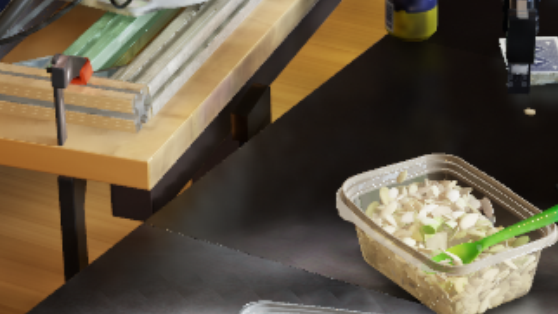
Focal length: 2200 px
- Please estimate how far the surface at x=179, y=63 lies from the surface at x=515, y=273. Use feet. Leave out the unit.
= 1.5
- camera to the surface at x=392, y=9 distance pls
Use feet. Leave out the unit.
= 7.8
- Work out how far the surface at x=517, y=243 is from the surface at x=106, y=19. Use feet. Leave out the unit.
= 1.8
